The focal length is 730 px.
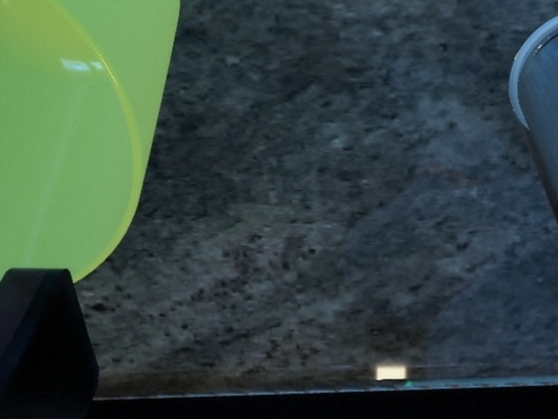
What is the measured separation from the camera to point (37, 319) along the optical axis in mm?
88

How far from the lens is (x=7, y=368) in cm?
8.2

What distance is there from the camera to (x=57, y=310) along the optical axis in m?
0.093

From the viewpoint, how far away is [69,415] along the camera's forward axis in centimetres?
9.7

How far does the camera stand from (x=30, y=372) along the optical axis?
86 millimetres

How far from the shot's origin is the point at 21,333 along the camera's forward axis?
0.086 m

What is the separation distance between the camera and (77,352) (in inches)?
3.92

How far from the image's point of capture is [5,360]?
0.083 m
